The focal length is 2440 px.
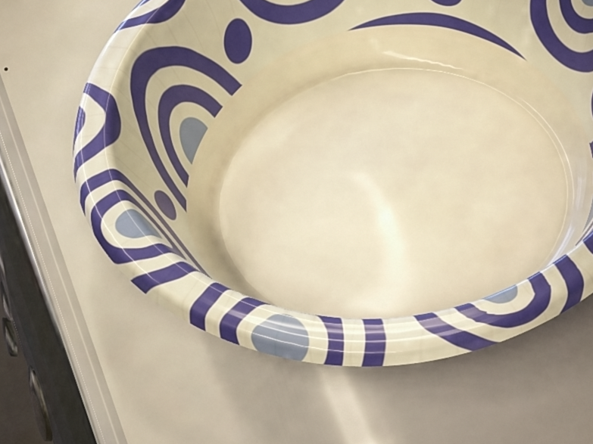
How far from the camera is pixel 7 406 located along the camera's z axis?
1.673 meters

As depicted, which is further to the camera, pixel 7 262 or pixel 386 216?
pixel 7 262

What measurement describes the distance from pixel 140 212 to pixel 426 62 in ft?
0.348

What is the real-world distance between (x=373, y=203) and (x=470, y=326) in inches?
3.07

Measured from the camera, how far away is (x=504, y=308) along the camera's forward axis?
55.0 cm

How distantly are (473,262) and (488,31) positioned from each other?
71 mm

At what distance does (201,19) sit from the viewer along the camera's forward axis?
0.630m

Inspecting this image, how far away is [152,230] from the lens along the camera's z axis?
578 millimetres

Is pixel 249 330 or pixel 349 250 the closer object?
pixel 249 330

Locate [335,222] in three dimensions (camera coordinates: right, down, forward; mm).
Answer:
(10, 0, 616)

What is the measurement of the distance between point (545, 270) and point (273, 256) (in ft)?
0.279

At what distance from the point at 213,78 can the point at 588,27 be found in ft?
0.321

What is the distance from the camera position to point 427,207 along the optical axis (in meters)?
0.615

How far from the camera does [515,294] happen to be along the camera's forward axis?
55.2cm

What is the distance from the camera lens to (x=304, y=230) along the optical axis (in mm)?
616

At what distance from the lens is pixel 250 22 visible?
0.639 m

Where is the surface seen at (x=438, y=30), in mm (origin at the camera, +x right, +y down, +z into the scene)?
(38, -51, 647)

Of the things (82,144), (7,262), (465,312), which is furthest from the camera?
(7,262)

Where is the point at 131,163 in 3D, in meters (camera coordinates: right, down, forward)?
(-0.041, -0.015, 0.600)

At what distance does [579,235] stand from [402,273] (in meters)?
0.045

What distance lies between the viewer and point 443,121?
0.635 m

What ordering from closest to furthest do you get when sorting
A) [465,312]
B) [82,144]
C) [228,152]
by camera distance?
[465,312]
[82,144]
[228,152]
